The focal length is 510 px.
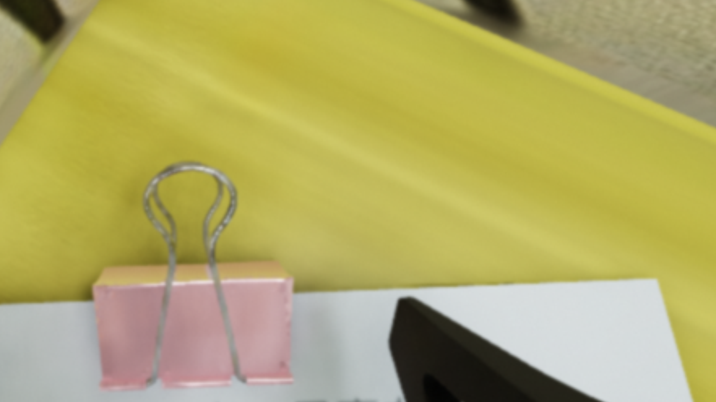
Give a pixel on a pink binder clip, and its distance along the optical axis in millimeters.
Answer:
(138,341), 121 millimeters

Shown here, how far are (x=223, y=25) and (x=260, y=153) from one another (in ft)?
0.151

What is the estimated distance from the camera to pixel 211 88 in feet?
0.506

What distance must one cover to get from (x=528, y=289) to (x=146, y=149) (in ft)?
0.373

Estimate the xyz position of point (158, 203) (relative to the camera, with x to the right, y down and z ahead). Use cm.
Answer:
(-5.9, 0.0, 13.9)

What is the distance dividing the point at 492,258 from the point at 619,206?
0.042 meters

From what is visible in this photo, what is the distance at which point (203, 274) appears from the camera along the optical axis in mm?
130

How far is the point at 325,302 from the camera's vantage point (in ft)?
0.479

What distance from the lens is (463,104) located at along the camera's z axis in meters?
0.180

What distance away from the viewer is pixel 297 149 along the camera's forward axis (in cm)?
15.9

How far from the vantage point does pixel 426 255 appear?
0.537ft

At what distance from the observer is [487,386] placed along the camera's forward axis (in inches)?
3.56

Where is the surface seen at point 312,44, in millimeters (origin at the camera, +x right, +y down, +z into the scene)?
(-17, -52, 169)

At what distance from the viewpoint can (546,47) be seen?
20.1 centimetres

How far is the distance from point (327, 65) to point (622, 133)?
3.61 inches
